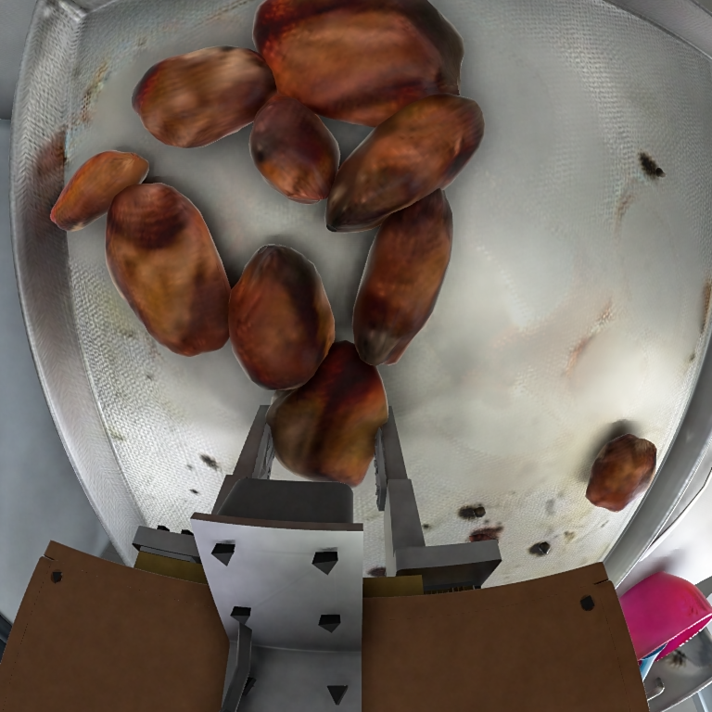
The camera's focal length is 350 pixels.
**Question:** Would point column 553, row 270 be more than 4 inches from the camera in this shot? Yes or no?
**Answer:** Yes.

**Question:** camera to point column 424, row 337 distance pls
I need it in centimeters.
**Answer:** Measured from the camera, point column 424, row 337 is 13.8 centimeters away.

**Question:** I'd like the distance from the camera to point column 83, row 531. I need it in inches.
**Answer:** Along the camera's viewing axis, point column 83, row 531 is 14.2 inches out.

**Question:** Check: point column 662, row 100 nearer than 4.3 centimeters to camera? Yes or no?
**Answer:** No.

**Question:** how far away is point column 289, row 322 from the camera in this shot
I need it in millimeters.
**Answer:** In this image, the depth of point column 289, row 322 is roughly 110 millimeters.

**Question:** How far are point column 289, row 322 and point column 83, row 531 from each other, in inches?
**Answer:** Going straight from point column 289, row 322 to point column 83, row 531 covers 20.5 inches.

